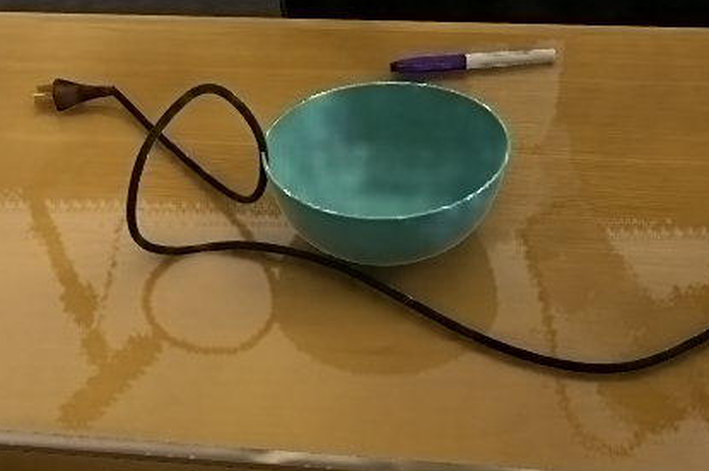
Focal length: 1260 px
Q1. What's the actual width of the teal bowl?
A1. roughly 16.8 centimetres

